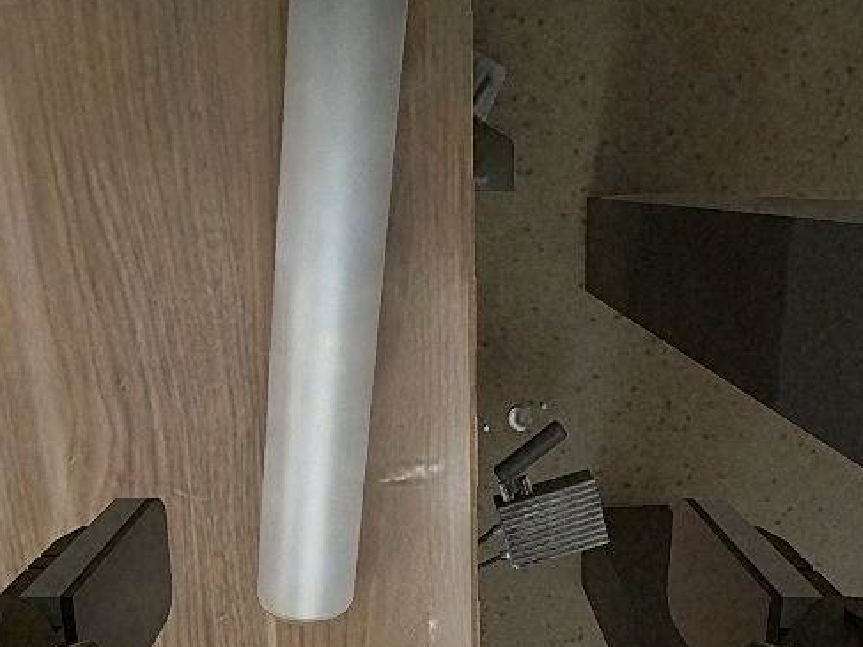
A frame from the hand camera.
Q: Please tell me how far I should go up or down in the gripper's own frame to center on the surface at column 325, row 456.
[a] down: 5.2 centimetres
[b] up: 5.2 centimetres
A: [a] down: 5.2 centimetres
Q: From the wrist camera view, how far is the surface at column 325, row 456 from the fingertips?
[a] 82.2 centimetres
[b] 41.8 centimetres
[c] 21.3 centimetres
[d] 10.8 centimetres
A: [c] 21.3 centimetres
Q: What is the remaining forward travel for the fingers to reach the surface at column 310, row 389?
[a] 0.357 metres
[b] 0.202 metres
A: [b] 0.202 metres
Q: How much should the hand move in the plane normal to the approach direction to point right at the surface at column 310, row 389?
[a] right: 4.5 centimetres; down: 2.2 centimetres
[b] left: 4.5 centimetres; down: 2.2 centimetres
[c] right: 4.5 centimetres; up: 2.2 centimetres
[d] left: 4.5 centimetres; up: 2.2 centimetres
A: [b] left: 4.5 centimetres; down: 2.2 centimetres
